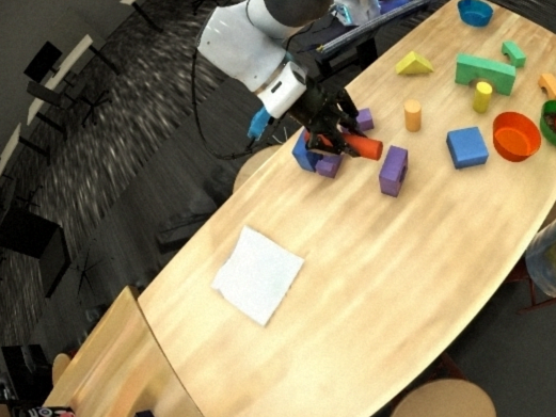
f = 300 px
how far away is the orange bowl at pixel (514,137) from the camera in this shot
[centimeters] 52.6
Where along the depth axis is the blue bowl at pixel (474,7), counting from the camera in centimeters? 68.3
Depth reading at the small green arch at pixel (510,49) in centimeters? 56.4
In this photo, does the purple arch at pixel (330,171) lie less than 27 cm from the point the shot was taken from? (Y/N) N
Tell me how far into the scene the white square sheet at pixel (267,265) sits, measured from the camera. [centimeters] 65.2
